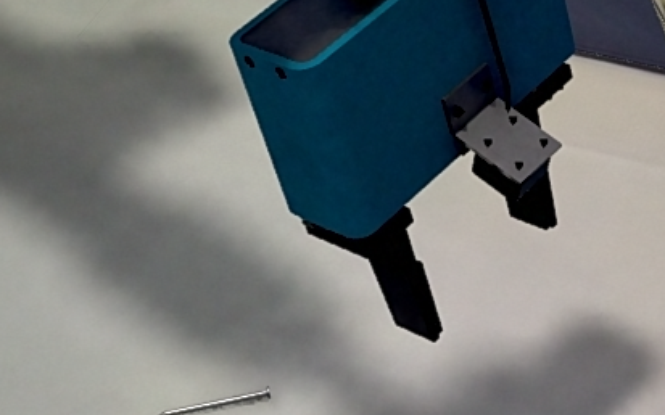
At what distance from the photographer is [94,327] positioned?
98.8 centimetres

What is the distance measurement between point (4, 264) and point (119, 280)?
0.069 meters

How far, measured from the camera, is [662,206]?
1.026m

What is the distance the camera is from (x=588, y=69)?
3.714 feet

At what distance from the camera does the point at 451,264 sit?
3.291 ft

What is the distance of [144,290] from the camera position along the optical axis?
100.8cm

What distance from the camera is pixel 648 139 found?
42.30 inches

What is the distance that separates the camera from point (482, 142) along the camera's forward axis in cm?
71.6

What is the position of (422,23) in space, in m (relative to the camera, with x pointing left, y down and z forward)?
(-0.034, -0.070, 0.688)

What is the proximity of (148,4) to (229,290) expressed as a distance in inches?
11.63

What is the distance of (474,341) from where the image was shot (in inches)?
37.61

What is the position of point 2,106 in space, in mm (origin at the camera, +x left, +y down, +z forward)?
(204, -63, 1148)

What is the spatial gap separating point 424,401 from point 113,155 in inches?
11.13

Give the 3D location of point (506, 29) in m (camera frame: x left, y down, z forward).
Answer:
(-0.070, -0.072, 0.725)

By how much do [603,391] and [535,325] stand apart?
6.0 centimetres

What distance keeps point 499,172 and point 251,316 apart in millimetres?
298

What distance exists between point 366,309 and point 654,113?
239mm

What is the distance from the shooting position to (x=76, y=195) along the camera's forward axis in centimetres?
107.6
